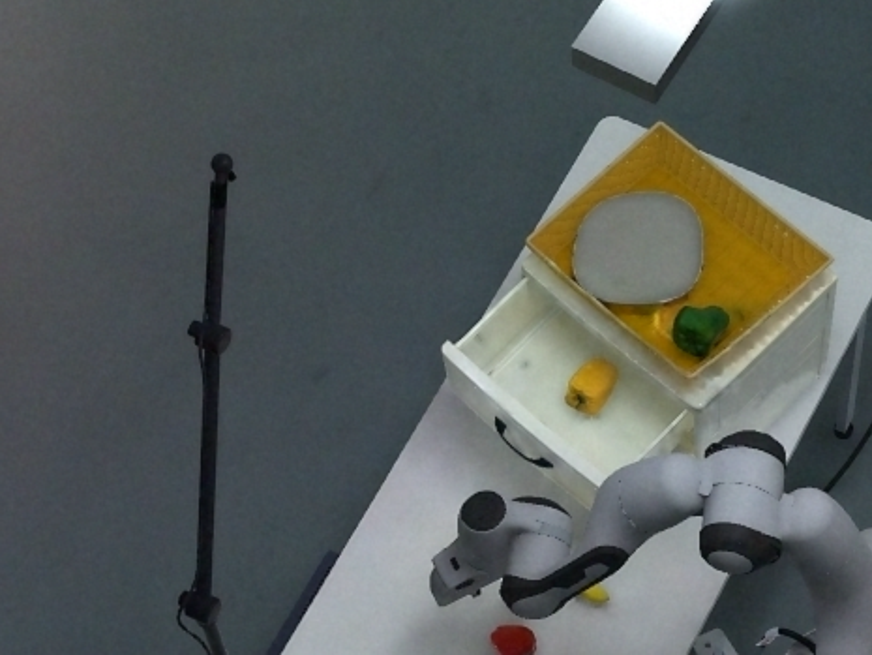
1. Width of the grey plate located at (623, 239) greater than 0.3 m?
no
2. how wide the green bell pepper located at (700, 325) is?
0.08 m
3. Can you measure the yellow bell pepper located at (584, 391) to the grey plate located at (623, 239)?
0.26 m
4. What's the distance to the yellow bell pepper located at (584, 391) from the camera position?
4.51 m
